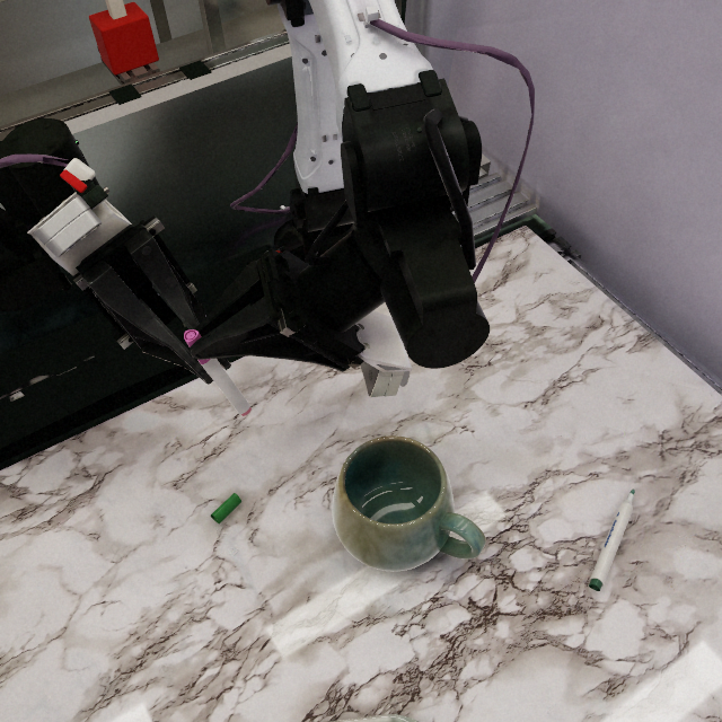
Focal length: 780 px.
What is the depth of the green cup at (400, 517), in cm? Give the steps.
Physical size: about 11.6 cm
Edge pixels: (358, 446), (426, 561)
Apparent size = sqrt((426 - 358)^2 + (561 - 446)^2) = 134 px
Distance from the camera = focal length * physical size / apparent size = 780 * 11.6 / 134 = 67.5 cm
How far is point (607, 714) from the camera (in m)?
0.629
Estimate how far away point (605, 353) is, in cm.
86.5
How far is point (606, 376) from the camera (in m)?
0.845
